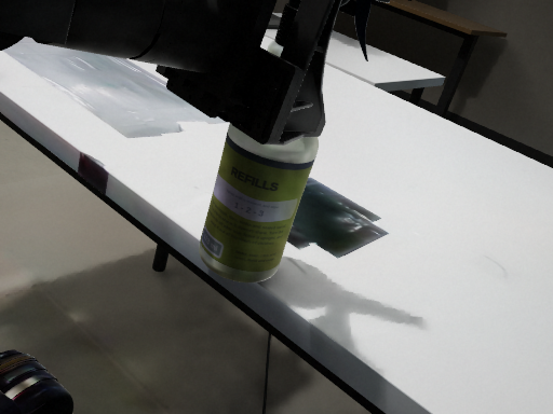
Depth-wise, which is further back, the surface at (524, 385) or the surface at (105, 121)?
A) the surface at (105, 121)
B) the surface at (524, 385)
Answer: A) the surface at (105, 121)
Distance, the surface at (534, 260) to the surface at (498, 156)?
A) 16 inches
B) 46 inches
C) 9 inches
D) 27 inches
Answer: A) 16 inches
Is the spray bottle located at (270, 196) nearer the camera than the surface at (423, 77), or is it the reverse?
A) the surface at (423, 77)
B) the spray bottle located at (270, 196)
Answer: B) the spray bottle located at (270, 196)
